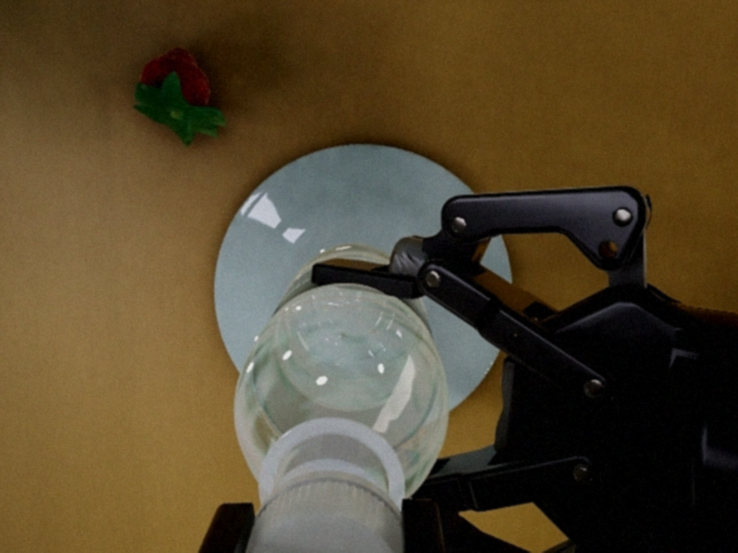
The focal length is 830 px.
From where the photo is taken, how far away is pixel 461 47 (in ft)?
1.376

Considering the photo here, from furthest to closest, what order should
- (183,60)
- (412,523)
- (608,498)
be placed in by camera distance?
(183,60) → (608,498) → (412,523)

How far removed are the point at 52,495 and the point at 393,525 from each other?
1.197ft

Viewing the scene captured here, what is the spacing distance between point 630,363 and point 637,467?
1.20 inches

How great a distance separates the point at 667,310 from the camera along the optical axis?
0.235m

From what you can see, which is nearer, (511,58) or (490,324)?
(490,324)

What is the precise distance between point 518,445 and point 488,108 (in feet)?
0.716

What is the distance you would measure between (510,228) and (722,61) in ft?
0.784

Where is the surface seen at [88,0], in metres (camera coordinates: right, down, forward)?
(-0.141, -0.139, 0.419)

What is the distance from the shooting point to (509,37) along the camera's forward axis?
0.418 metres

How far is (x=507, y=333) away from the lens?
24.5 centimetres

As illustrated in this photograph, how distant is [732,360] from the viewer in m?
0.216

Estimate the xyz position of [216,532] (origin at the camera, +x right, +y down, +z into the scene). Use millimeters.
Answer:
(-26, 44, 144)

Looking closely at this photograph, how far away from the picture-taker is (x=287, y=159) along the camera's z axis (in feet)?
1.410

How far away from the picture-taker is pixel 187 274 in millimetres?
440

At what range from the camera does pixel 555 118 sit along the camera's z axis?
1.391 feet

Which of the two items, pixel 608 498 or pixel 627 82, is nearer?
pixel 608 498
